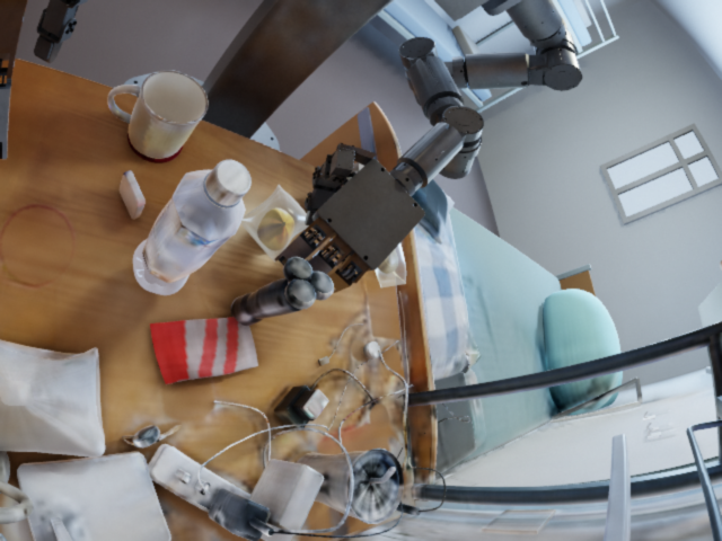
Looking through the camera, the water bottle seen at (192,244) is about 260 mm away.
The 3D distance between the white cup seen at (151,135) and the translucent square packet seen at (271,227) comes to 197 mm.
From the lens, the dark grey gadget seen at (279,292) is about 344 mm away.
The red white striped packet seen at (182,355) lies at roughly 350 mm from the camera.
